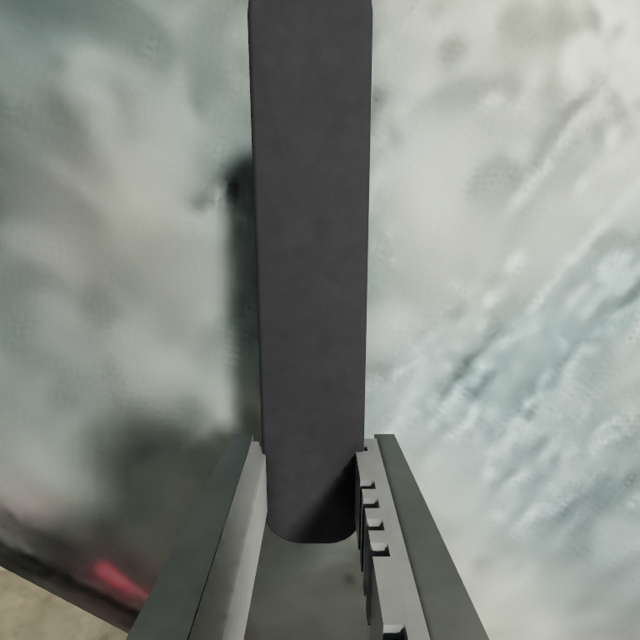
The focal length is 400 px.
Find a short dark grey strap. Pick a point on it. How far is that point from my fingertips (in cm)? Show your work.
Where the fingertips would meet: pixel (313, 466), depth: about 7.3 cm
Short dark grey strap: pixel (296, 37), depth: about 5.4 cm
Ahead = object depth - fingertip depth = 5.4 - 7.3 = -1.9 cm
Right of the fingertips: about -0.2 cm
Down from the fingertips: about -6.5 cm
Straight-line distance = sqrt(ahead^2 + right^2 + down^2) = sqrt((-1.9)^2 + (-0.2)^2 + (-6.5)^2) = 6.8 cm
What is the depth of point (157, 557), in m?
0.12
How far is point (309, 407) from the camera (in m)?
0.07
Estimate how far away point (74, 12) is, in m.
0.09
